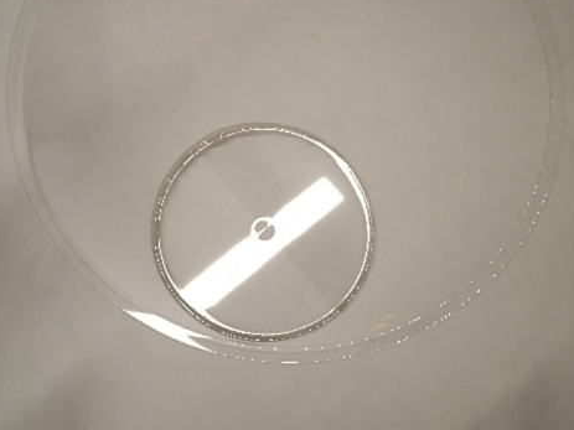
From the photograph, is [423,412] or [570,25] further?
[570,25]

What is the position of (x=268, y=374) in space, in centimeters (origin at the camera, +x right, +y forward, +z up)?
(-0.4, 19.6, -3.7)

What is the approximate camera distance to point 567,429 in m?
0.198

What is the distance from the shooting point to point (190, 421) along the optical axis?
193 millimetres

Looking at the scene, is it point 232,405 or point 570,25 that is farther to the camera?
point 570,25

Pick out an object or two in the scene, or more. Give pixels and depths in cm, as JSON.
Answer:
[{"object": "transparent cup", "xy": [304, 174], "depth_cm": 20.6}]

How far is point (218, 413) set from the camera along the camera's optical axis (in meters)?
0.194

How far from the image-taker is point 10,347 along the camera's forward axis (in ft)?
0.637

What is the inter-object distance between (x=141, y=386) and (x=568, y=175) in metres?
0.116

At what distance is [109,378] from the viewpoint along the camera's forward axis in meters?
0.194

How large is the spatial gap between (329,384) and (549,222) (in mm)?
67

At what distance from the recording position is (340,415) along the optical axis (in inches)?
7.69

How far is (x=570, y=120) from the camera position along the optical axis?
0.707ft

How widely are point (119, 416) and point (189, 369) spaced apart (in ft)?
0.063

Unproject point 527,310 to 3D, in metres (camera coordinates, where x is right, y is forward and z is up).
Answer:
(0.057, 0.204, -0.023)

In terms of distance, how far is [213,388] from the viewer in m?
0.195

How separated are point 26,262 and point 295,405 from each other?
72 millimetres
